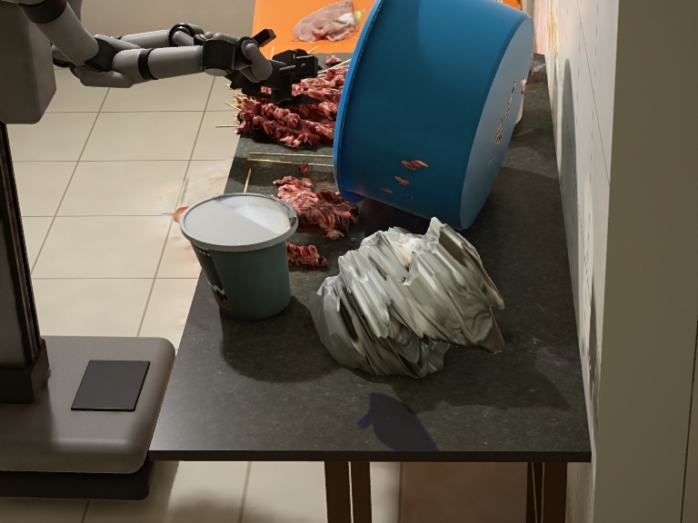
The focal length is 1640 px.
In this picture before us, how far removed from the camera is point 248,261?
2923 mm

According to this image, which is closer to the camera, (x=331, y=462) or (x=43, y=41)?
(x=331, y=462)

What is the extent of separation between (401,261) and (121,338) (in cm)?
132.1

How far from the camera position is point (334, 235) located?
127.60 inches

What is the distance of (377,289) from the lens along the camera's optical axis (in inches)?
111.09

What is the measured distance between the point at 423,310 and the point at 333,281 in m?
0.218

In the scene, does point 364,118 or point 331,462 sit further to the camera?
point 364,118

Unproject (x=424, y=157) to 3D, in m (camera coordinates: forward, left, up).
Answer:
(3.035, -0.140, 0.193)

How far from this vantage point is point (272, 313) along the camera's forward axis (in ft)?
9.856

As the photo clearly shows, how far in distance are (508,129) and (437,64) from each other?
14.98 inches

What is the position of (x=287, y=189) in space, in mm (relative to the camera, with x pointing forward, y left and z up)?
(3400, 127, 150)

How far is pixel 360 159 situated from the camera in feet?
10.194

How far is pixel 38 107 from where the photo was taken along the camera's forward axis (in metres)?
3.402

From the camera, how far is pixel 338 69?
12.691 feet

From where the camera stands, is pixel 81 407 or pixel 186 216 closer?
pixel 186 216

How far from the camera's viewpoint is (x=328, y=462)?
2.844 m

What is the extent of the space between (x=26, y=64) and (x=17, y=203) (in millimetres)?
418
